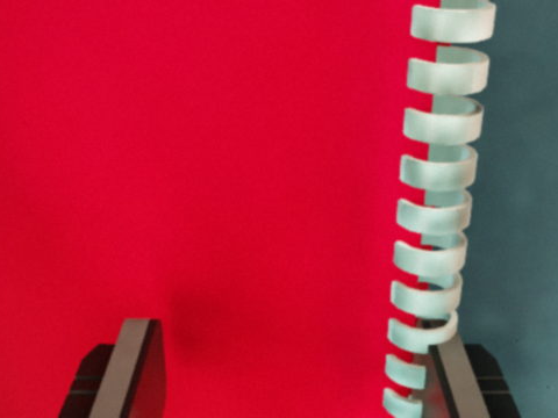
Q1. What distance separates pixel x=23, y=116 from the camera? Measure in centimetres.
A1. Roughly 15.6 centimetres.

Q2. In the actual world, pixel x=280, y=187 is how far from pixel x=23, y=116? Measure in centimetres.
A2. approx 5.7 centimetres

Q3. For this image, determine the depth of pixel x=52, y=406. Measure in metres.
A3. Approximately 0.191 metres.

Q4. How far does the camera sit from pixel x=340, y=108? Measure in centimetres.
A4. That's 13.2 centimetres.

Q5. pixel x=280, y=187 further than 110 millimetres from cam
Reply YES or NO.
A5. YES

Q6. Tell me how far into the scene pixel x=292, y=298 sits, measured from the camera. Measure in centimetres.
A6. About 15.3 centimetres from the camera.

